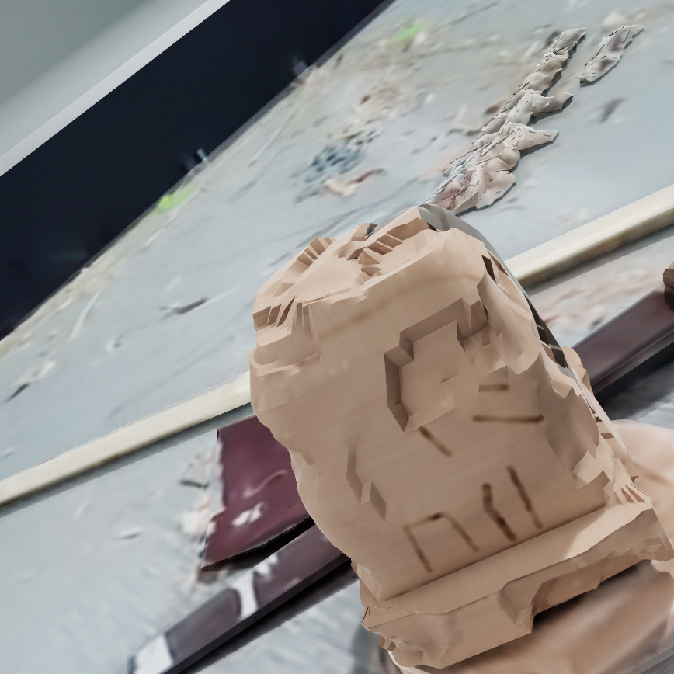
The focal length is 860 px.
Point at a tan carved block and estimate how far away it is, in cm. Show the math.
Pixel: (416, 490)
Endpoints: (342, 235), (534, 616)
Size in the image = √((534 − 342)² + (616 − 235)²) = 427 px
Real size ≈ 8.8 cm
Distance = focal length × real size / size in the image = 860 × 8.8 / 427 = 17.7 cm
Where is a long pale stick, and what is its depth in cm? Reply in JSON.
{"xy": [673, 208], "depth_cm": 30.5}
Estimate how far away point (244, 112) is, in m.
0.887
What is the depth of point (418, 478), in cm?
17.3
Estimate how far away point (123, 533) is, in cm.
35.5
